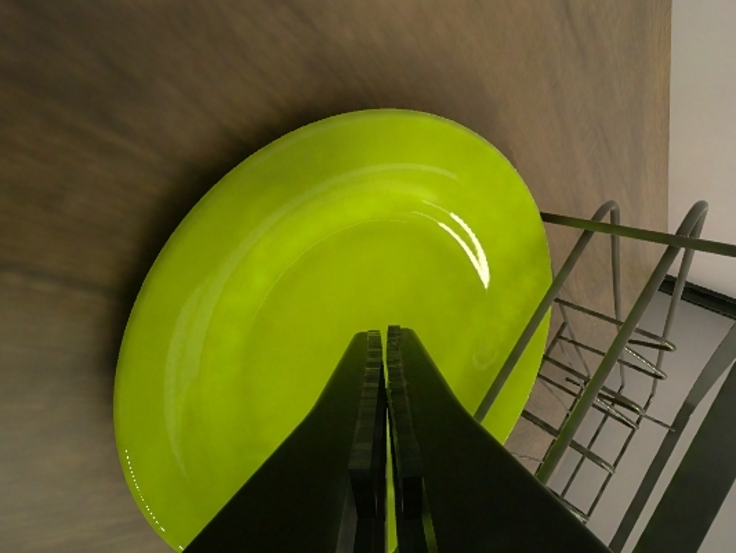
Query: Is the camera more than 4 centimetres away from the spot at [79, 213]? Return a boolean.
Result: True
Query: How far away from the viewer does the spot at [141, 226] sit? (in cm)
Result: ~9.9 centimetres
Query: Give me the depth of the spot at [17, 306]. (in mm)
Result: ~89 millimetres
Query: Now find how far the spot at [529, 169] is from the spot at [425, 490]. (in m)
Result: ~0.203 metres
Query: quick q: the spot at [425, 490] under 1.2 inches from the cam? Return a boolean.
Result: False
